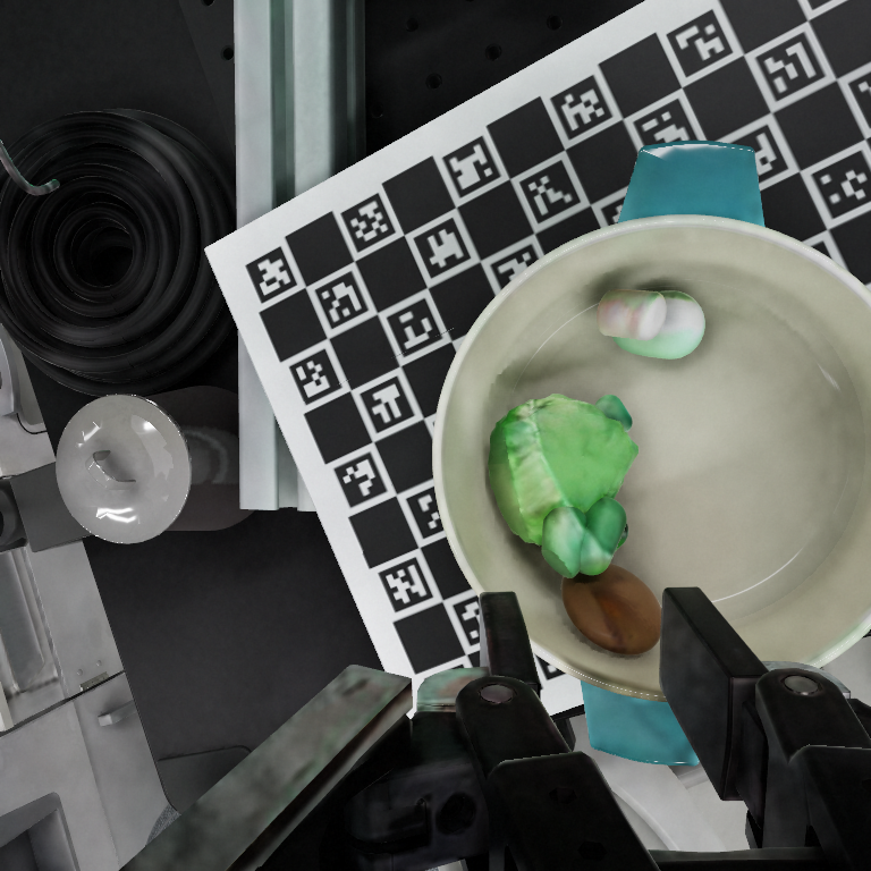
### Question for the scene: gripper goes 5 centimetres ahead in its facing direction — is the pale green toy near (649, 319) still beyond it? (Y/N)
Y

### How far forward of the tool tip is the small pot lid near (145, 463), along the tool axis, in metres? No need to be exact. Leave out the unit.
0.14

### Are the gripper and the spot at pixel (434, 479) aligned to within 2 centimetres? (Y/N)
N

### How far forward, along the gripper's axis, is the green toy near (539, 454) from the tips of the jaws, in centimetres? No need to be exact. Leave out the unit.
9

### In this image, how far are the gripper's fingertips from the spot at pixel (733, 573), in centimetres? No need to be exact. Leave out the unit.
12

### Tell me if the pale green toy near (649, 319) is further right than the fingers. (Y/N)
Y

